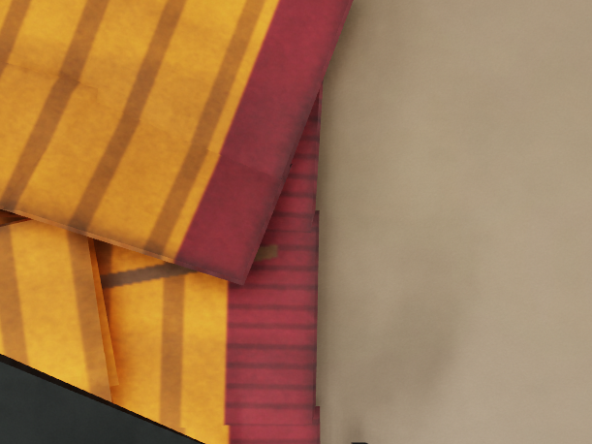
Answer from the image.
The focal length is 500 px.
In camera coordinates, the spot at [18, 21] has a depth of 18.0 cm.
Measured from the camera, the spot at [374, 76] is 18.8 cm away.
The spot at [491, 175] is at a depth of 18.5 cm.
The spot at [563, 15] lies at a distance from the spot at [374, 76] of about 7.4 cm.
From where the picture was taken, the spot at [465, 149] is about 18.5 cm away.
